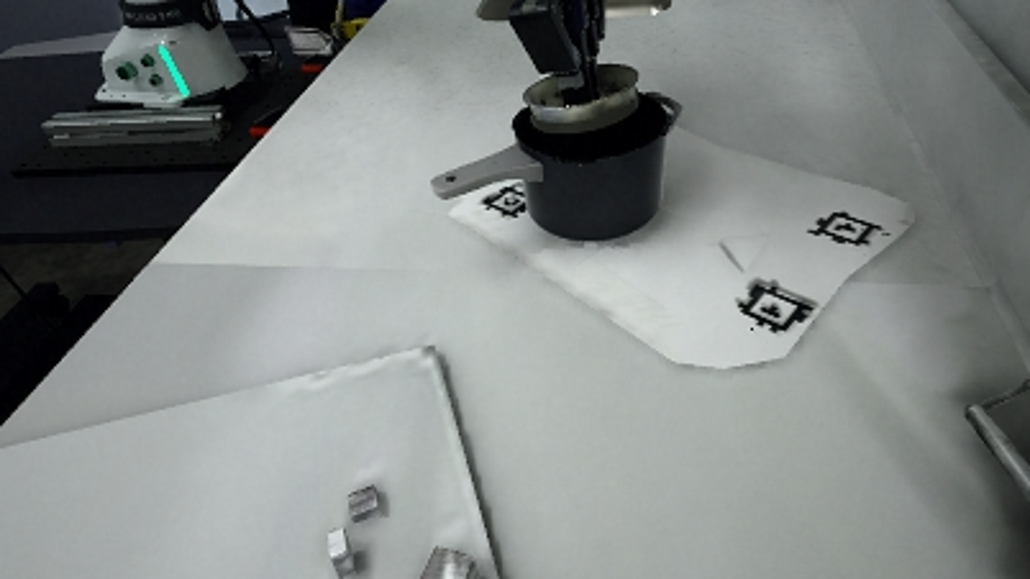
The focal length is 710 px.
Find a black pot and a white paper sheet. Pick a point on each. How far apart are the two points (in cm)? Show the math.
Black pot: at (572, 175), depth ≈ 48.8 cm
White paper sheet: at (723, 236), depth ≈ 52.0 cm
Offset in the image plane ≈ 12.1 cm
Depth offset = 52.0 - 48.8 = 3.2 cm
Straight-line distance = sqrt(offset in the image plane^2 + depth offset^2) = sqrt(12.1^2 + 3.2^2) = 12.5 cm
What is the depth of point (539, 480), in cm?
37.6
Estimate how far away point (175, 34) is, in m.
1.007
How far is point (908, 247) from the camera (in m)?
0.494
